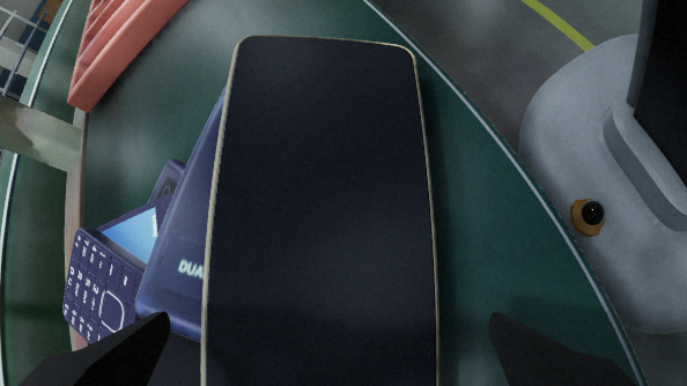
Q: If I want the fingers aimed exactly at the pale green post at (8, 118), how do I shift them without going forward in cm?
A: 31.0 cm to the left, 8.1 cm up
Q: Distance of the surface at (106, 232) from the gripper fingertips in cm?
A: 14.5 cm
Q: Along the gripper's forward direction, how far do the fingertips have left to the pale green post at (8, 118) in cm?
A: 17.7 cm
